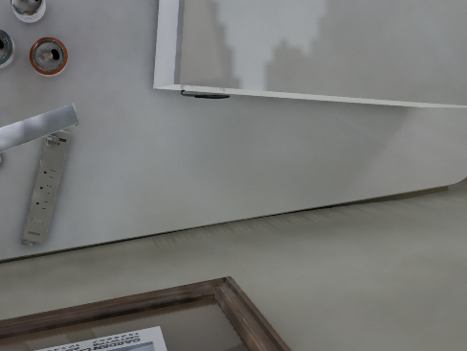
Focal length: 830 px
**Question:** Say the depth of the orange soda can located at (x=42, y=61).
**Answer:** The orange soda can located at (x=42, y=61) appears at a camera distance of 4.6ft.

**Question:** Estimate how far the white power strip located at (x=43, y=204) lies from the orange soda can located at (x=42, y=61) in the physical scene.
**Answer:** The estimated distance from the white power strip located at (x=43, y=204) to the orange soda can located at (x=42, y=61) is 0.9ft.

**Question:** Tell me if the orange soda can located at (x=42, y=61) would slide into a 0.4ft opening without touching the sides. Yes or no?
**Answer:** Yes.

